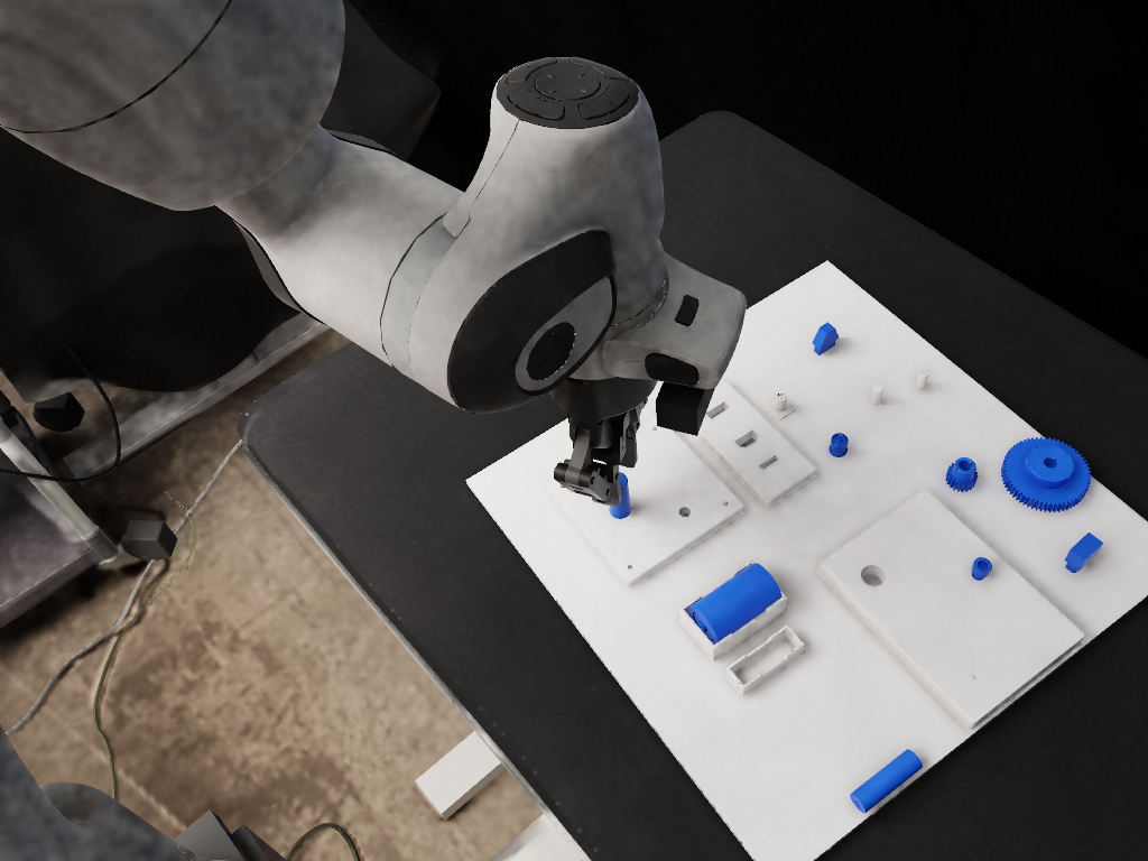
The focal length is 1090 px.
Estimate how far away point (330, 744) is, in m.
1.604
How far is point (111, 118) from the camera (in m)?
0.297
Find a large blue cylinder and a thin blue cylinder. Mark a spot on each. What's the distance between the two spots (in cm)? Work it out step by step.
Large blue cylinder: at (750, 592), depth ≈ 76.1 cm
Thin blue cylinder: at (899, 767), depth ≈ 69.9 cm
Offset across the image ≈ 13.4 cm
Depth offset = 76.1 − 69.9 = 6.2 cm
Straight-line distance = √(offset across the image² + depth offset²) = √(13.4² + 6.2²) = 14.8 cm
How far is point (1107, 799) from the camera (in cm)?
69.5
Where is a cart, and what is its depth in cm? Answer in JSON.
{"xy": [29, 493], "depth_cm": 181.2}
